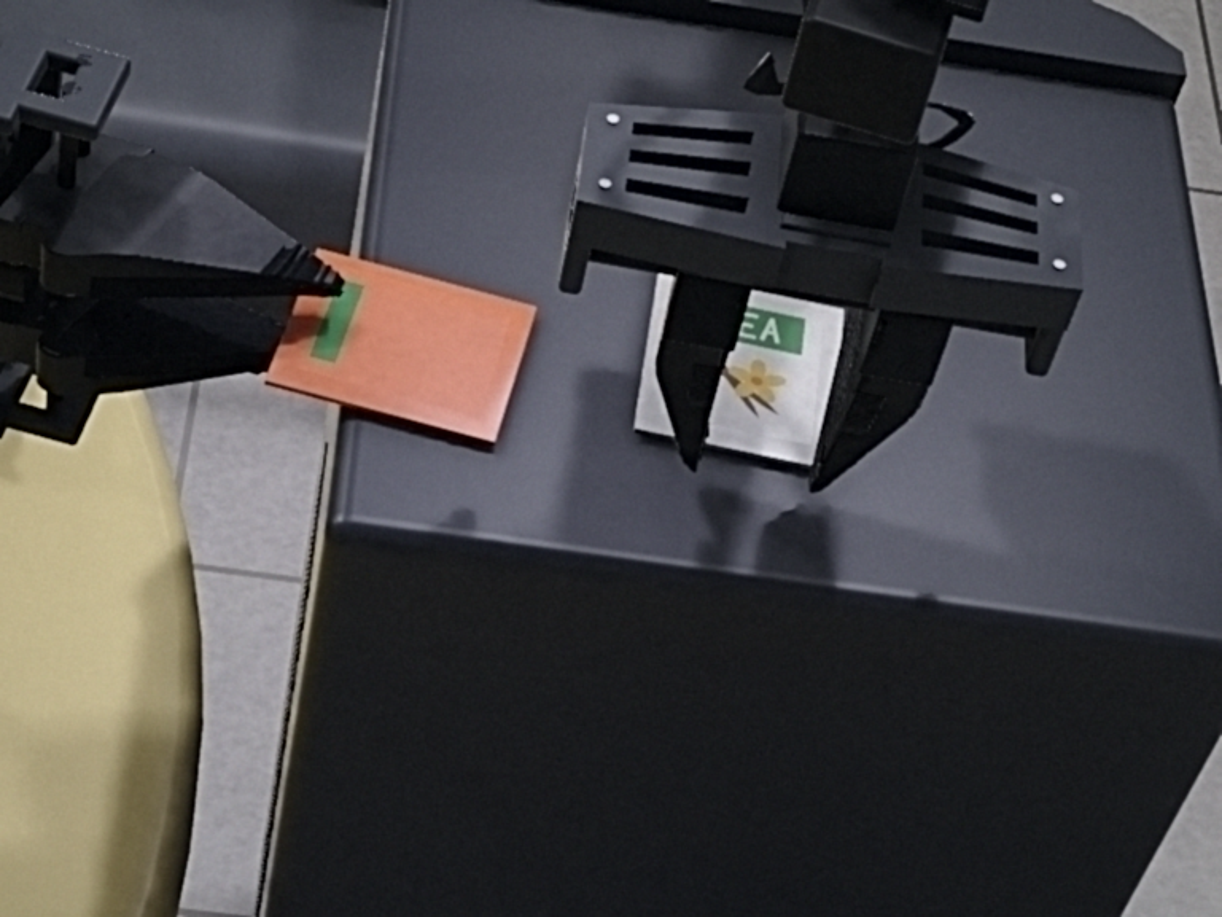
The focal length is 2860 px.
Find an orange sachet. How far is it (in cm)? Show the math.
Position in the image: (363, 360)
Edges: (291, 316), (515, 376)
Apparent size = sqrt((515 - 291)**2 + (376 - 316)**2) = 232 px
Real size ~ 7.4 cm
Depth = focal length * real size / apparent size = 2860 * 7.4 / 232 = 91.2 cm
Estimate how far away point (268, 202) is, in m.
2.15
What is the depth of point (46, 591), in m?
1.15
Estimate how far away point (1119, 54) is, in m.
1.08
